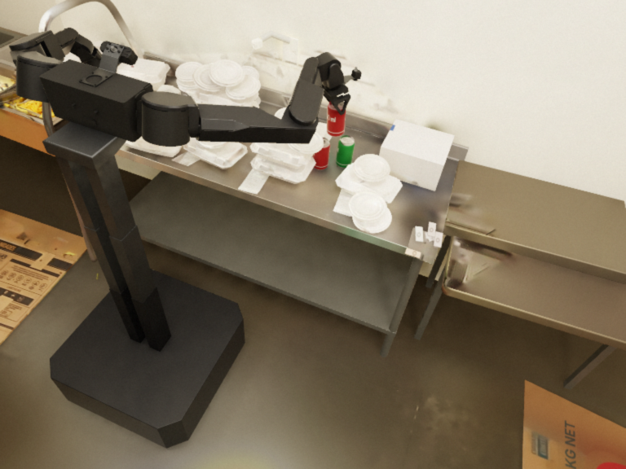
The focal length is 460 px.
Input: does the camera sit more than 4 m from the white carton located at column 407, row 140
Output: no
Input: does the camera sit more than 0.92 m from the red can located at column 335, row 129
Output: yes
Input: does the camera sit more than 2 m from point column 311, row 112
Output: no
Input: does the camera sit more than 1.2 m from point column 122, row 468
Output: yes
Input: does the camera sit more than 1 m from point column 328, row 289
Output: yes
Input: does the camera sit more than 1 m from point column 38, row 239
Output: yes
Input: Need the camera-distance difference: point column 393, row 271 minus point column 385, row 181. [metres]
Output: 0.55
